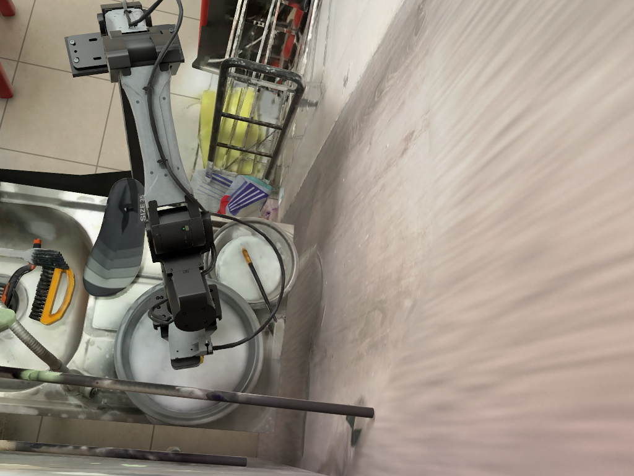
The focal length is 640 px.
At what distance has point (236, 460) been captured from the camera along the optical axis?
0.751 m

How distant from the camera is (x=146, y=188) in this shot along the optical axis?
833mm

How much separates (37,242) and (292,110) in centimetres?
59.9

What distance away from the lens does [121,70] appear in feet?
2.652

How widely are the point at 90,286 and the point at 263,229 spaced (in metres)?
0.310

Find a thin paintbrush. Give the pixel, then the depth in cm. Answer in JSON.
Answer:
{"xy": [245, 255], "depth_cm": 113.3}

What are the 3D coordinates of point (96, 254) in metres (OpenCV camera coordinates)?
(-0.378, 0.028, 1.098)

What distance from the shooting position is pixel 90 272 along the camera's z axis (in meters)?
1.089

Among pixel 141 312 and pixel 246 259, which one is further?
pixel 246 259

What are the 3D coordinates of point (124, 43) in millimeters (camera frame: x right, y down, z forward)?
(-252, -253, 833)

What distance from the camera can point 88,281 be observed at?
1.086 m

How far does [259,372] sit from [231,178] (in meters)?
0.939

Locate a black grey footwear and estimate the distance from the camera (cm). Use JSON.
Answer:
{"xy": [121, 260], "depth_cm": 110.5}

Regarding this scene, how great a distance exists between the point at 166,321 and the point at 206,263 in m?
0.247

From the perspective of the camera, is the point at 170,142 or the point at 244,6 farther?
the point at 244,6

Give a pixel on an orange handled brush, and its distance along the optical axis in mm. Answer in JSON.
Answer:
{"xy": [51, 273], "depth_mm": 1189}

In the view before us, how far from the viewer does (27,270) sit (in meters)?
1.184

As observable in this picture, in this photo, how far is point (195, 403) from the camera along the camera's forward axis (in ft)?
3.355

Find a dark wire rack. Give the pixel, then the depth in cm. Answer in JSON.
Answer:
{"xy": [257, 67], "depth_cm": 129.5}

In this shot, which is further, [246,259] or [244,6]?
[244,6]

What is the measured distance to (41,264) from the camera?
46.46 inches
